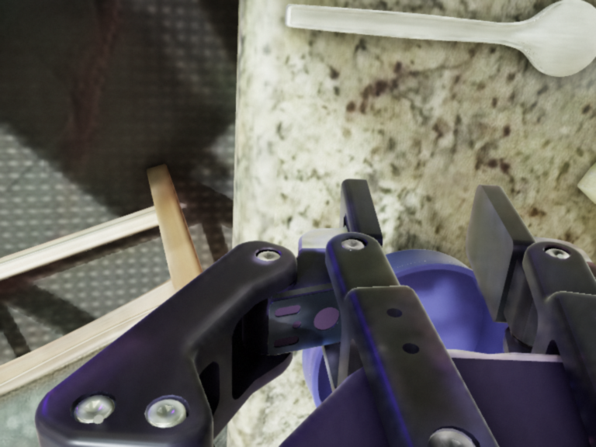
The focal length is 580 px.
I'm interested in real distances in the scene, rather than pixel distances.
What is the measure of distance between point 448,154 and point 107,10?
98.1 centimetres

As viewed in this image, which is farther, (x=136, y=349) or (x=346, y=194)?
(x=346, y=194)

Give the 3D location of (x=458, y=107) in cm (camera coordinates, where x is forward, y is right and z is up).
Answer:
(28.7, 8.0, 5.8)

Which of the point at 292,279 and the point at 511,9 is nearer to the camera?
the point at 292,279

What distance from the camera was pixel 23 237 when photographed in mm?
1199

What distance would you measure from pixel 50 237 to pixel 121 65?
0.393 metres

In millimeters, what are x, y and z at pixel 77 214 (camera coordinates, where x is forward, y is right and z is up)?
(1215, -465, 19)

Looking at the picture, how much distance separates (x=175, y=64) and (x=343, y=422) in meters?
1.166

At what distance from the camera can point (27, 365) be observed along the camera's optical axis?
0.695 meters

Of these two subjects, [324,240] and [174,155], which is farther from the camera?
[174,155]

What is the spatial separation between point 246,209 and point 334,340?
0.534ft

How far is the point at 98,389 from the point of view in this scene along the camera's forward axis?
8.1 cm

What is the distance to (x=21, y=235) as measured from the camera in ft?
3.925

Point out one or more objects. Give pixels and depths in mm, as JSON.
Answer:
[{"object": "white spoon", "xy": [559, 51], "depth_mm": 276}]

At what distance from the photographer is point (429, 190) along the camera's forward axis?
300mm

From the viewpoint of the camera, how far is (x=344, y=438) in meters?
0.078

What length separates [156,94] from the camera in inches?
46.19

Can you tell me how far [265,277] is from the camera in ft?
0.359
